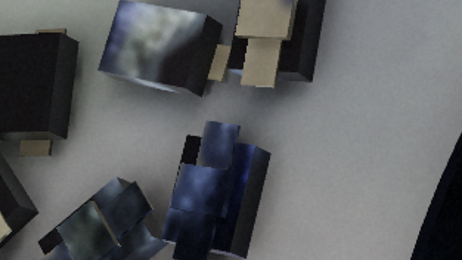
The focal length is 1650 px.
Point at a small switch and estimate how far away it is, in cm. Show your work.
Location: (266, 53)
Endpoints: (237, 12), (321, 27)
Apparent span = sqrt((321 - 237)**2 + (27 - 12)**2) = 85 px
Physical span ~ 2.1 cm
Distance = focal length * physical span / apparent span = 1650 * 2.1 / 85 = 40.8 cm
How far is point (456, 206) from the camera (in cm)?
33.8
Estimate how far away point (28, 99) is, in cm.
41.8
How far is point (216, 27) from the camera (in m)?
0.41
